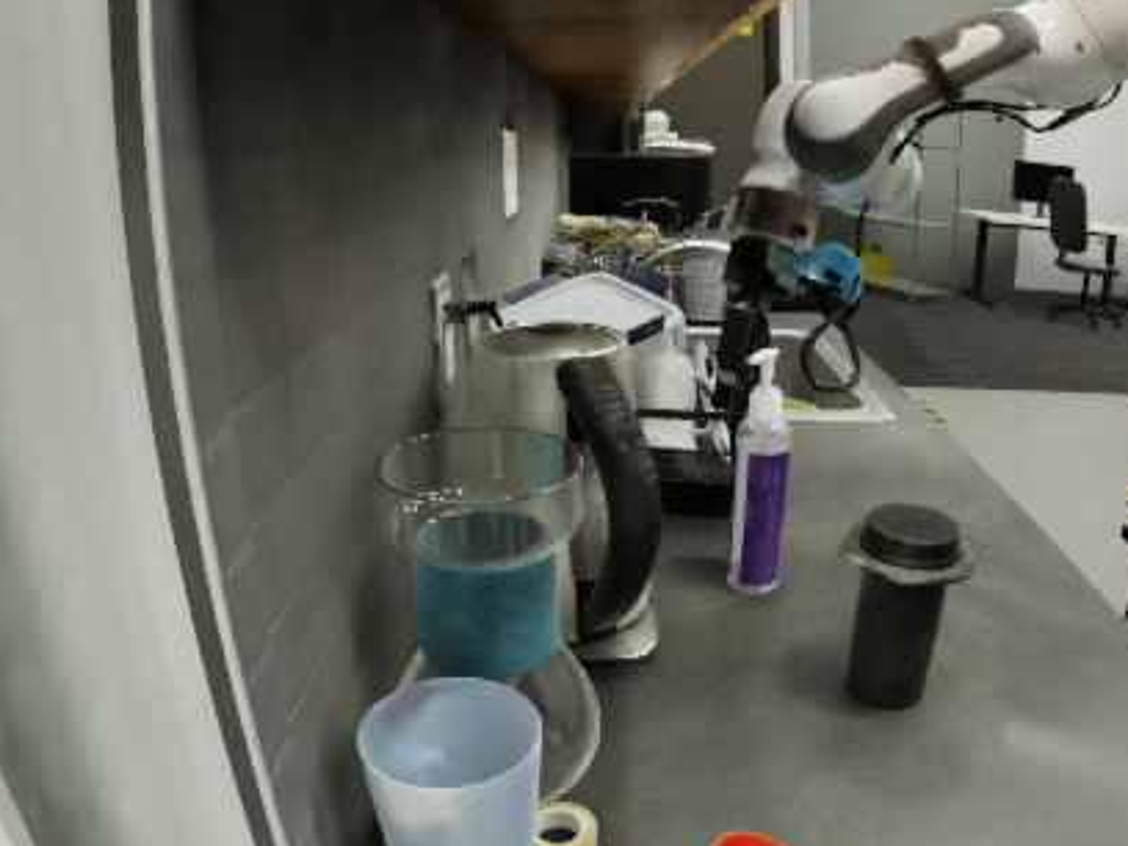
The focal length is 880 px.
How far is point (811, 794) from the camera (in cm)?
51.7
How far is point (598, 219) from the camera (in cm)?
216.8
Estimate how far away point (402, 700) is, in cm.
44.0
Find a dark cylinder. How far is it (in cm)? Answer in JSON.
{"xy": [897, 653], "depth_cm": 57.2}
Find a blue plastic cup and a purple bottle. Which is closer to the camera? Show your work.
Blue plastic cup: pixel (460, 833), depth ≈ 38.0 cm
Purple bottle: pixel (756, 559), depth ≈ 73.9 cm
Depths: 38.0 < 73.9
Closer to the camera: blue plastic cup
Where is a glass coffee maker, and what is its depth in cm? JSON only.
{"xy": [471, 496], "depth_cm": 53.2}
